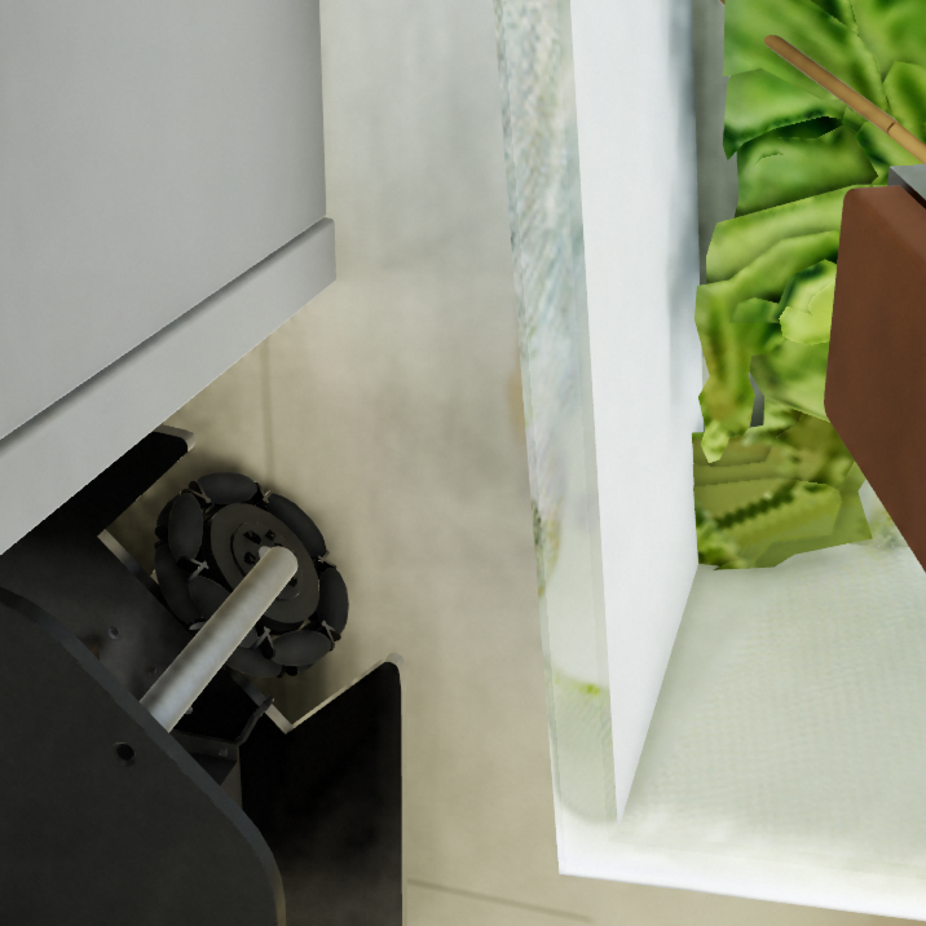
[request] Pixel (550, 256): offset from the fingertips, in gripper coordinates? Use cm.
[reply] right: 6.5, down: 14.8 and forward: 38.9
